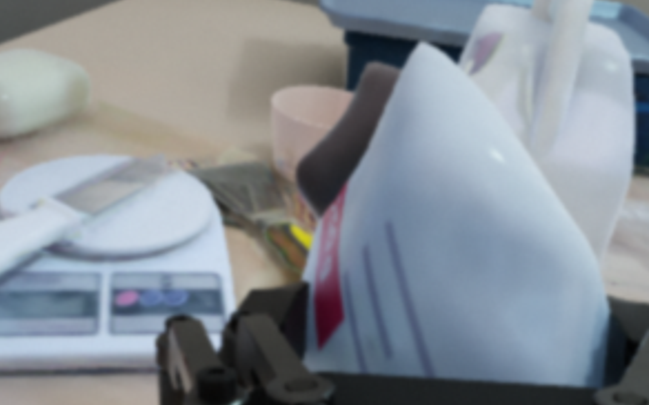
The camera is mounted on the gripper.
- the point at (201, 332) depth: 15 cm
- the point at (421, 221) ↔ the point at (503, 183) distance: 2 cm
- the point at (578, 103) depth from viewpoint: 43 cm
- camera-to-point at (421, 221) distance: 17 cm
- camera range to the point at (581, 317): 17 cm
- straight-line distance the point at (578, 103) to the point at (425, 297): 29 cm
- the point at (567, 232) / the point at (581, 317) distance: 2 cm
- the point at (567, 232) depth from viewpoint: 17 cm
